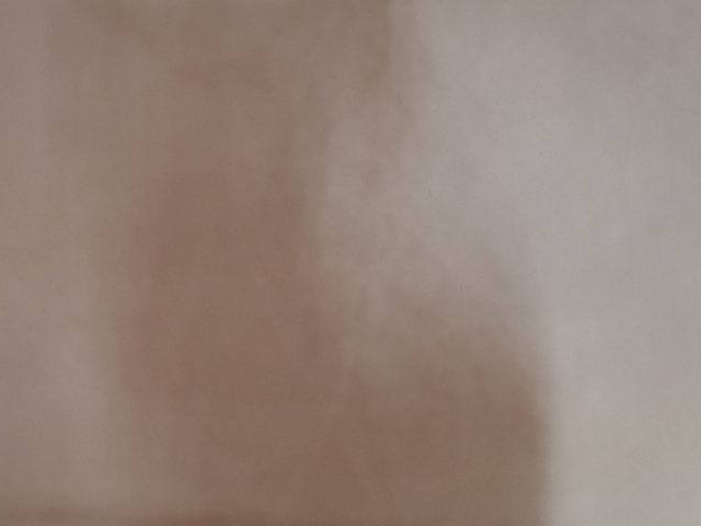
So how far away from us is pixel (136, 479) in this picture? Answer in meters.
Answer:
0.139 m
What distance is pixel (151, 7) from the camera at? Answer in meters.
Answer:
0.128 m
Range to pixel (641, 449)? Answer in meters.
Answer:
0.133 m
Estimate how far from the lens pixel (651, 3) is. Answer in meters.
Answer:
0.123 m
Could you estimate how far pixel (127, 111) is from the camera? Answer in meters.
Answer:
0.130 m
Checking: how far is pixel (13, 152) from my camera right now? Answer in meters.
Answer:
0.132 m
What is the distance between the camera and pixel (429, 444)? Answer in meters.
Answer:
0.135 m
